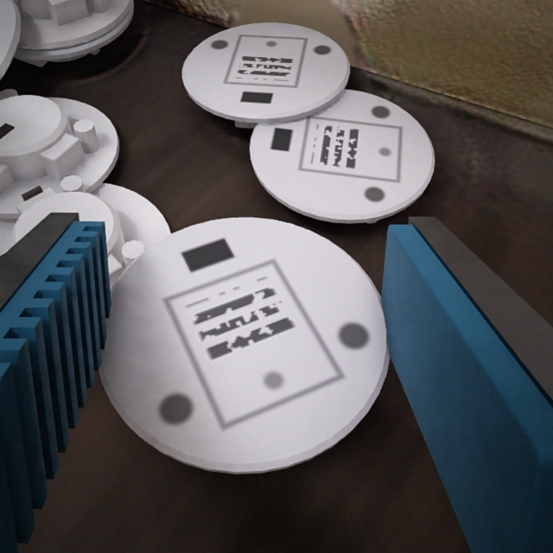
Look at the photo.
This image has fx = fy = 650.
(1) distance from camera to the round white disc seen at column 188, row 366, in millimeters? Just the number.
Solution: 83
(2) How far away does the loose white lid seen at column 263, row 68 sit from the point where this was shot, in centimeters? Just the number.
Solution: 15.0
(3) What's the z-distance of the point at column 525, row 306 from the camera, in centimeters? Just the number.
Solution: 6.1
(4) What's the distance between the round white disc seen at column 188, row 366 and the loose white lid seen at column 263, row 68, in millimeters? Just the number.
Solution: 90
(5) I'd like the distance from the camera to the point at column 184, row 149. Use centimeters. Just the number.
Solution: 15.1
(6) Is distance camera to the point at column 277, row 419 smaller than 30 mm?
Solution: No
